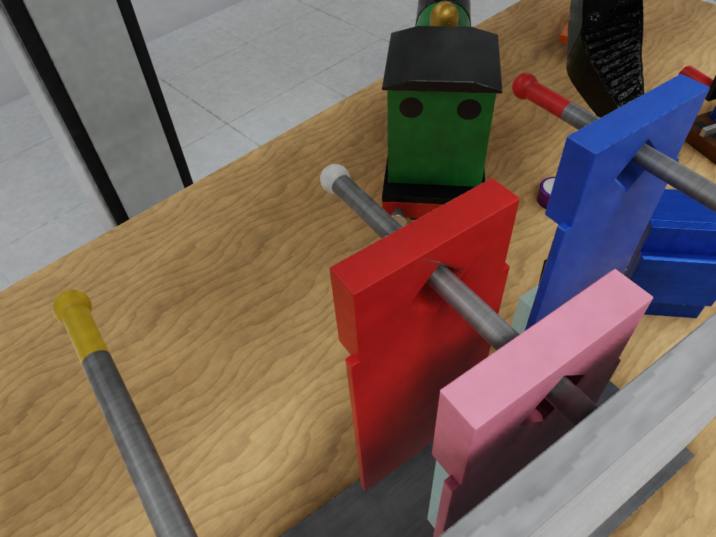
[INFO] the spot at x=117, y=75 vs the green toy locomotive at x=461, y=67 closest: the green toy locomotive at x=461, y=67
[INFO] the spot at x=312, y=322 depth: 26 cm
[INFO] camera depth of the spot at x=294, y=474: 22 cm
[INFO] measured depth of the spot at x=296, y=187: 33 cm
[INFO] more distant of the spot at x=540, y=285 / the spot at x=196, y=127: the spot at x=196, y=127
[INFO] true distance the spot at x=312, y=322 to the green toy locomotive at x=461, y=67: 13 cm
